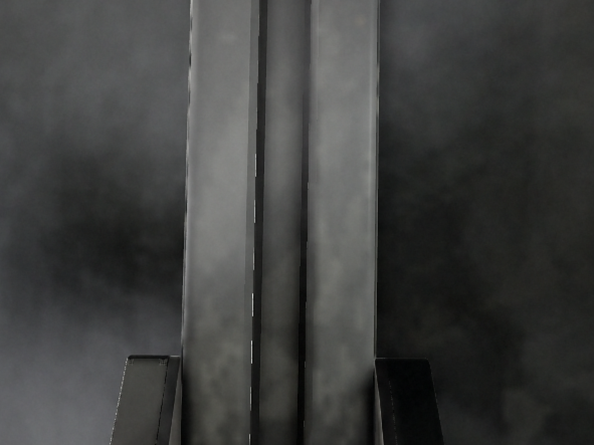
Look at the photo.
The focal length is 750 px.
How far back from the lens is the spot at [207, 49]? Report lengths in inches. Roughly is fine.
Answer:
4
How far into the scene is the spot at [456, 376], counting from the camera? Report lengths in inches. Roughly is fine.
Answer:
5
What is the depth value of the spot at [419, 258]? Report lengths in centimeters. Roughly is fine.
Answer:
12
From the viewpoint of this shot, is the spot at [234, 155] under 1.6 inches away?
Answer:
no
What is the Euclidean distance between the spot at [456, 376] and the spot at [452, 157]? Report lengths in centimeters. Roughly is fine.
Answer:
3
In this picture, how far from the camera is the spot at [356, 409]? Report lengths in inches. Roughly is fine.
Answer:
4
